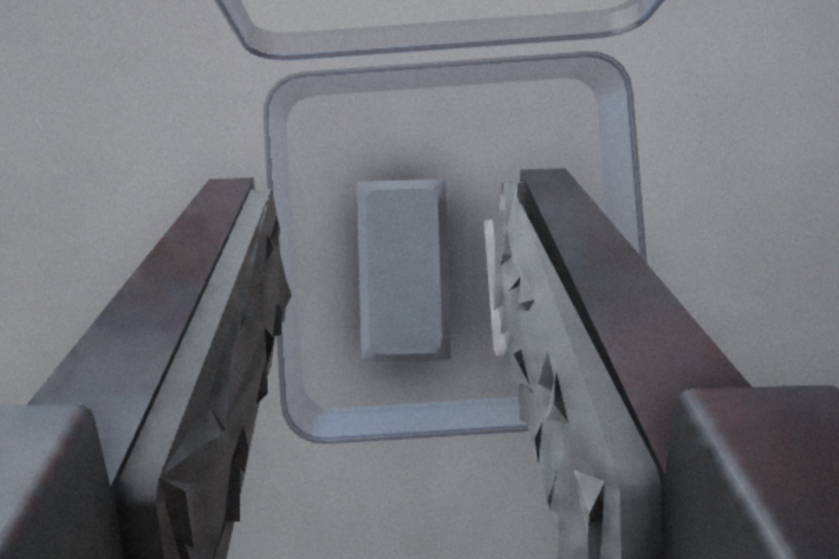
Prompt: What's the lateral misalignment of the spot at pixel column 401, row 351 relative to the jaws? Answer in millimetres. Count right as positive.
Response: 2

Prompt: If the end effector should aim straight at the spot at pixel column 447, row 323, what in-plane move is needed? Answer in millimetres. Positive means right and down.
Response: 9, 29

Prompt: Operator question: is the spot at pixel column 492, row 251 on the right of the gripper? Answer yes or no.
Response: yes

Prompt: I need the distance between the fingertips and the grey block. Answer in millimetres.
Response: 40

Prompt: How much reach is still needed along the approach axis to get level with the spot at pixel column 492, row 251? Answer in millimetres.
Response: 36

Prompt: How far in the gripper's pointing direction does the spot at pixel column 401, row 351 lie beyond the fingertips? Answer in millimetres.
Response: 29

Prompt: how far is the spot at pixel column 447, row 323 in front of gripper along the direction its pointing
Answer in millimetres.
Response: 32

